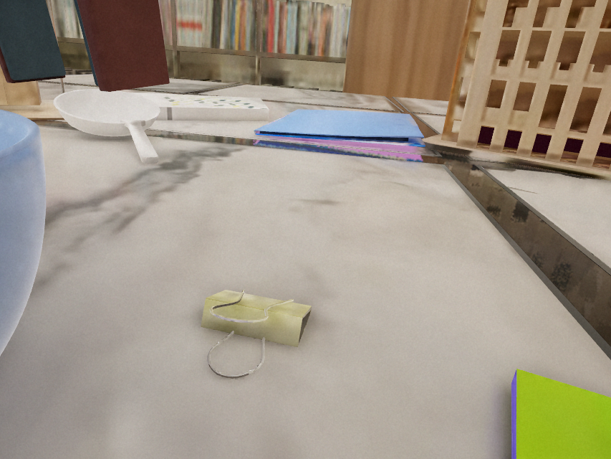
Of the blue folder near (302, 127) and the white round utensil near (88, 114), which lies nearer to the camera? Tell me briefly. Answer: The closer one is the white round utensil.
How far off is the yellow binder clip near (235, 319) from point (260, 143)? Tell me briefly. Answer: Looks like 41 cm.
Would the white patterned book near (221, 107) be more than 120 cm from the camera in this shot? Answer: No
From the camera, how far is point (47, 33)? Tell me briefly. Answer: About 16 cm from the camera.
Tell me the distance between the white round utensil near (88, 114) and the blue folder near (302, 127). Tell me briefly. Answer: Straight line: 28 cm.
